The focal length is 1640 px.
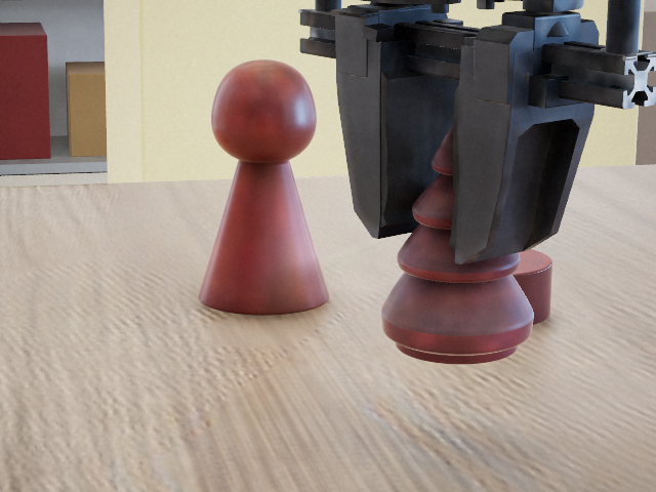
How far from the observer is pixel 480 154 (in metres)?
0.34

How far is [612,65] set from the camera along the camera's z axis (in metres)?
0.32

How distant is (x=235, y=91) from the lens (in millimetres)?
472

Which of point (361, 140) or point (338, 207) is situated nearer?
point (361, 140)

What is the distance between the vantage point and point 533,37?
33.2 cm

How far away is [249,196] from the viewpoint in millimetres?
481

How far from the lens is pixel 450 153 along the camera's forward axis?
0.36 m

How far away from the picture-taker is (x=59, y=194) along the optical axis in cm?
64.5

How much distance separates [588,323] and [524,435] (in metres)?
0.10

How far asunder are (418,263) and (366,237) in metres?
0.22

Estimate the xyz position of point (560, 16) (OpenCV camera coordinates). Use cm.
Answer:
(4.7, -4.7, 33.6)

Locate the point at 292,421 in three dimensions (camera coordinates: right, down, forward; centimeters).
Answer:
(-0.8, 4.2, 39.0)

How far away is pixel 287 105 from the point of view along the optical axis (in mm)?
471

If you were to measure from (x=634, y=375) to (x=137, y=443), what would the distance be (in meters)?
0.13

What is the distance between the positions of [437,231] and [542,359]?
9.0 centimetres

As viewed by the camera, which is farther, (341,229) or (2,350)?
(341,229)
